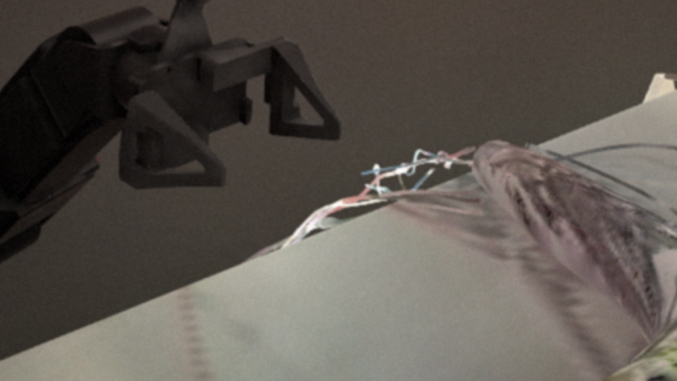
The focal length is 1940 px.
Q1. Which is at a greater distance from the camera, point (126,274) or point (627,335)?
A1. Point (126,274)

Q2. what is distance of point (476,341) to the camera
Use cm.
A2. 58.5 centimetres

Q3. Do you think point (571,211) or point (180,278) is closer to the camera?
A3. Point (571,211)

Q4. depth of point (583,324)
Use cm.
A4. 59.1 centimetres

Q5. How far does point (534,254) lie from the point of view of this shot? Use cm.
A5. 63.8 centimetres

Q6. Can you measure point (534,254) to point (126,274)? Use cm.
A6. 263.6 centimetres

